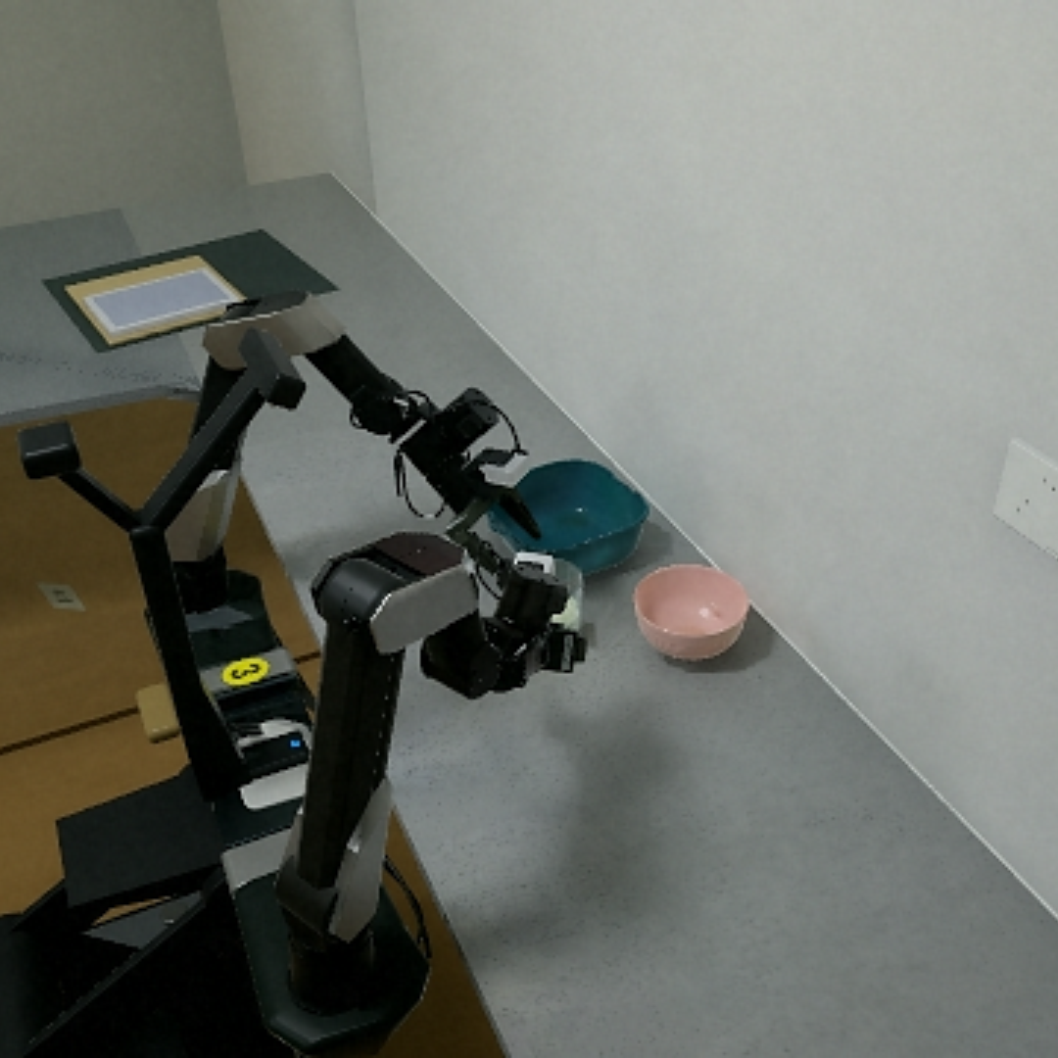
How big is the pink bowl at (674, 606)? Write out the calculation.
Real size ~ 14.5 cm
Edges: (635, 611), (746, 611)
Size in pixels = 746 - 635 = 111 px
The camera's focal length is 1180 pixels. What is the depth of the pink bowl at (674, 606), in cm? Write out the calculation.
Depth = focal length * real size / size in pixels = 1180 * 14.5 / 111 = 154.1 cm
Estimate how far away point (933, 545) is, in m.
1.234
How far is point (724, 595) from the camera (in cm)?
157.9
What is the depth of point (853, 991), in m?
1.141
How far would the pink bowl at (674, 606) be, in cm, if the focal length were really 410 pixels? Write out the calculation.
Depth = focal length * real size / size in pixels = 410 * 14.5 / 111 = 53.6 cm
